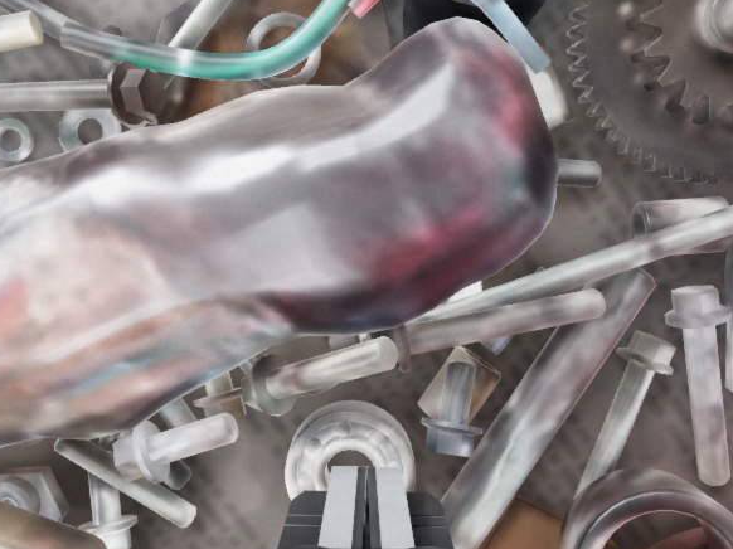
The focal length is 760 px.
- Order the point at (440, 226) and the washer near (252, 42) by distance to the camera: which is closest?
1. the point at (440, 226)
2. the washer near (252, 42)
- 1
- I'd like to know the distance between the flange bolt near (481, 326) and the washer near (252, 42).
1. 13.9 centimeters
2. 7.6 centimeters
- 2
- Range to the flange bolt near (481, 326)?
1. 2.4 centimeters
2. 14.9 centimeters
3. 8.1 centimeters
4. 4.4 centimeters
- 2
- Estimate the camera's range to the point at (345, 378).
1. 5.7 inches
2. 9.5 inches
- 1
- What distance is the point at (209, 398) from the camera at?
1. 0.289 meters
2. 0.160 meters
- 2
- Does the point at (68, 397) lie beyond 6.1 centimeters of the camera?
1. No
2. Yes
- 2
